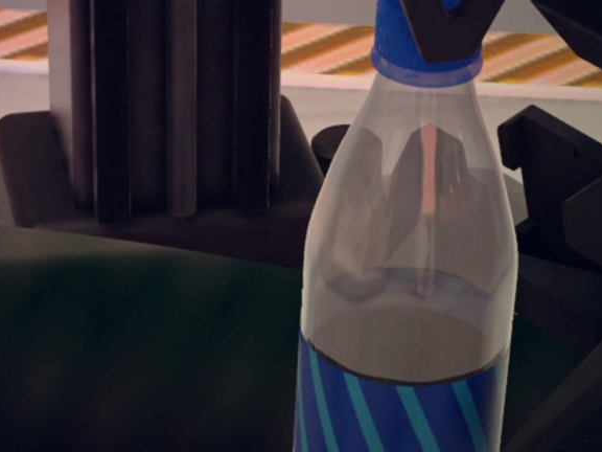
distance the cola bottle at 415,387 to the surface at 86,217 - 2 feet
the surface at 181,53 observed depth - 4 feet
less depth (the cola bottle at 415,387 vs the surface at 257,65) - the cola bottle at 415,387
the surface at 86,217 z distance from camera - 4 feet
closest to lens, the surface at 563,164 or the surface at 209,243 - the surface at 563,164
